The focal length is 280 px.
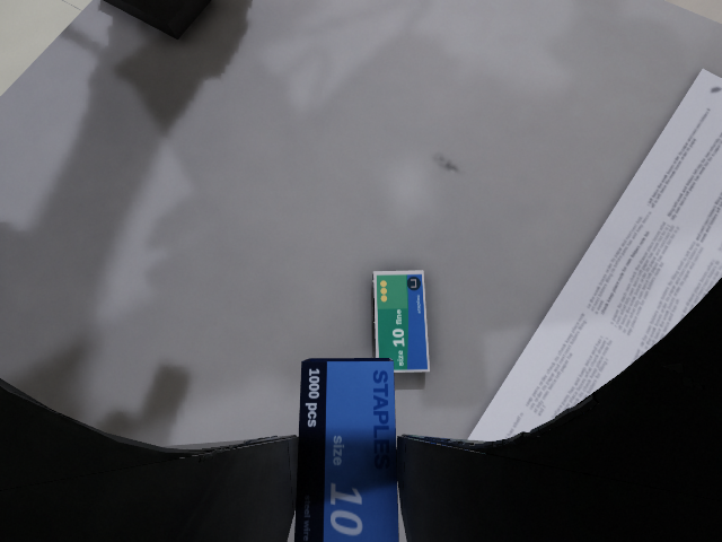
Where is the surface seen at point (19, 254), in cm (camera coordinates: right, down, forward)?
(-20.9, -1.0, 17.4)

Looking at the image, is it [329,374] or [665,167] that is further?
[665,167]

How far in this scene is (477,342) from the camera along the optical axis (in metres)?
0.160

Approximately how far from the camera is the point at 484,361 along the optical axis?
15.8cm

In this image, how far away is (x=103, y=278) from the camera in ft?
0.559

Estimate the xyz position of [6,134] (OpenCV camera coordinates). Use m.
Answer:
(-0.237, -0.091, 0.190)

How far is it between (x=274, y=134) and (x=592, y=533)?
8.33 inches

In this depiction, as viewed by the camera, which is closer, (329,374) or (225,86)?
(329,374)

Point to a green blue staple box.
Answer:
[401,296]

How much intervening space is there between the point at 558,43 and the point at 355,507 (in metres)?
0.287

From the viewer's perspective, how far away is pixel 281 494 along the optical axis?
0.066 meters

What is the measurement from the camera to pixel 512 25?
20.0 centimetres

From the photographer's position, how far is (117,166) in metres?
0.184

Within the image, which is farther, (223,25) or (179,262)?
(223,25)

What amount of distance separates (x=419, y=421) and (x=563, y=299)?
0.106 m

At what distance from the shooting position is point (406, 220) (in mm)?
174

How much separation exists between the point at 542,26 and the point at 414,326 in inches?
9.04

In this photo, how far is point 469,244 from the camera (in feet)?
0.560
